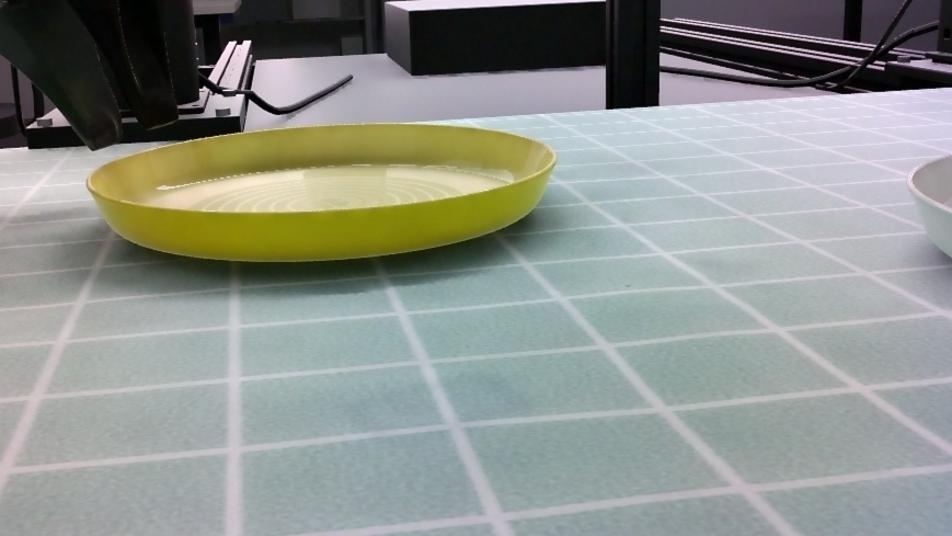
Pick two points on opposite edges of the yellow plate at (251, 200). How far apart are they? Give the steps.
Real span: about 15.9 cm
Opposite edges: (97, 207), (548, 178)
Span in pixels = sqrt((548 - 97)^2 + (207 - 178)^2) = 452 px
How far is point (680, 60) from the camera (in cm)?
118.2
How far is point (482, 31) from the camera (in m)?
1.14
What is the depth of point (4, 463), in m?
0.22
